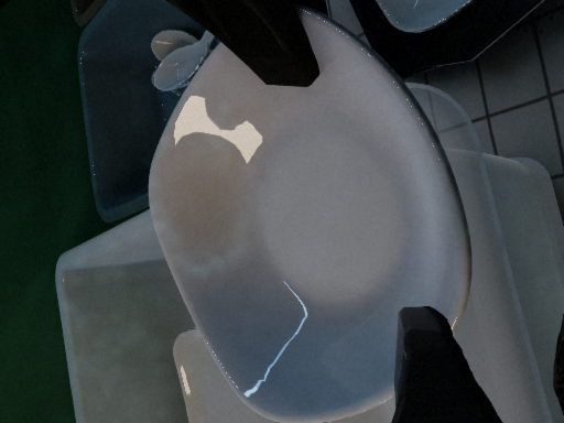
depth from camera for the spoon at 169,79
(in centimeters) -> Approx. 62.0 cm
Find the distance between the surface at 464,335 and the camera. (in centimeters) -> Approx. 21.4 cm
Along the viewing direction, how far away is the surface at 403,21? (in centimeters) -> Approx. 36.9 cm
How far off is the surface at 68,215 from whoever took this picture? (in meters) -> Approx. 0.666 m
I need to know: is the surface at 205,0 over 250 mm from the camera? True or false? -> False
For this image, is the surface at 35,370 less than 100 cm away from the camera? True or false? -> True
